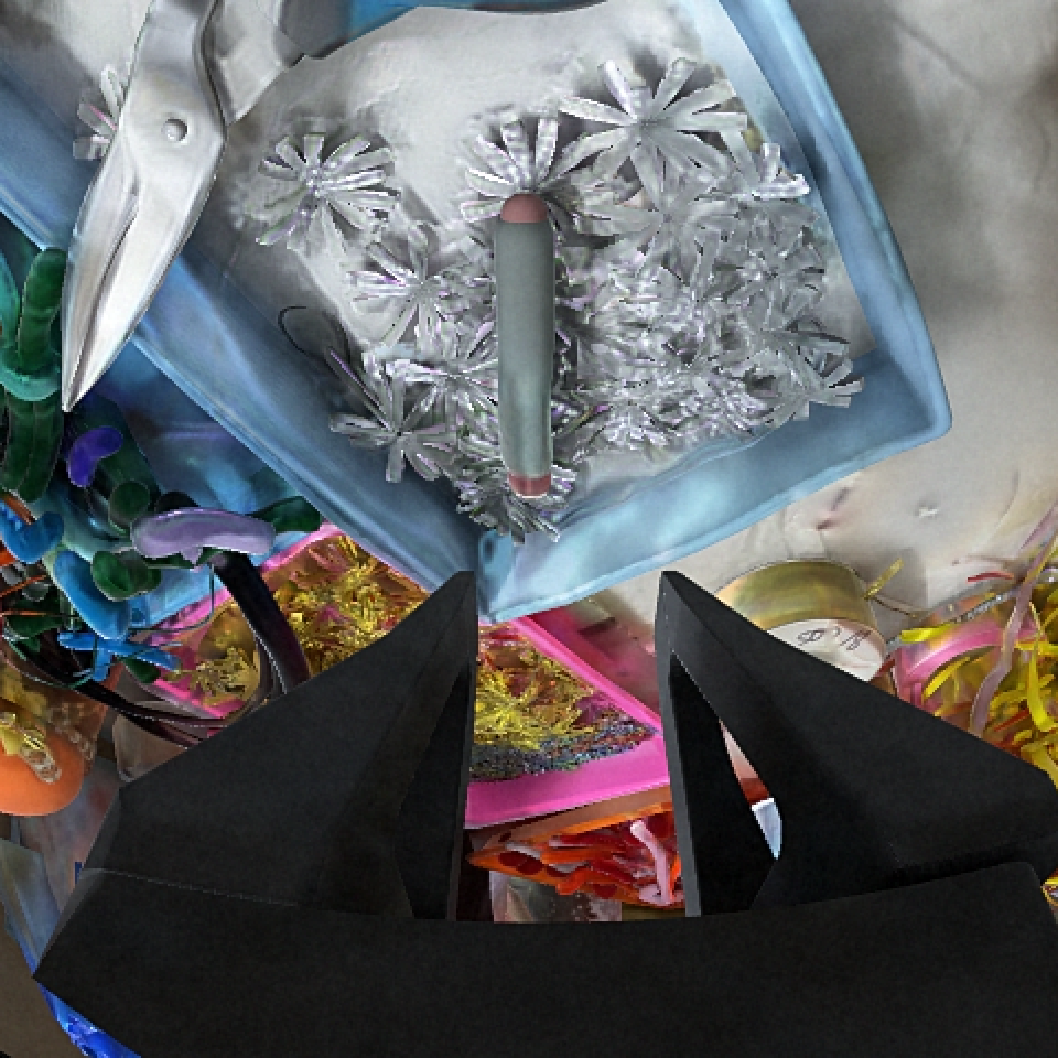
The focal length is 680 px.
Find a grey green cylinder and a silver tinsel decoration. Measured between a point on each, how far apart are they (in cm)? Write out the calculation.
Grey green cylinder: at (530, 424), depth ≈ 14.6 cm
Silver tinsel decoration: at (611, 364), depth ≈ 15.2 cm
Difference across the image ≈ 2.4 cm
Depth difference = 15.2 - 14.6 = 0.6 cm
Total distance = √(difference across the image² + depth difference²) = √(2.4² + 0.6²) = 2.5 cm
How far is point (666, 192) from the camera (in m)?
0.124
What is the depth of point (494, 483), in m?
0.174
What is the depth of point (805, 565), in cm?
22.4
